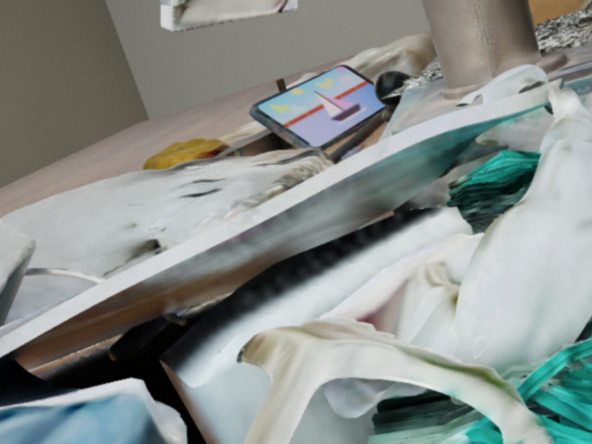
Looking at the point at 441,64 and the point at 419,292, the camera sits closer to the point at 419,292.
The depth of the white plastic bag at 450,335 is 16.6 cm.
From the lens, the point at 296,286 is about 21.9 cm away.
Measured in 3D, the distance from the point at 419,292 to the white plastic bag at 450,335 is 2.6 cm.
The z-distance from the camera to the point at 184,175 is 65.2 cm.
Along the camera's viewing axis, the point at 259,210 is 19.3 cm out.
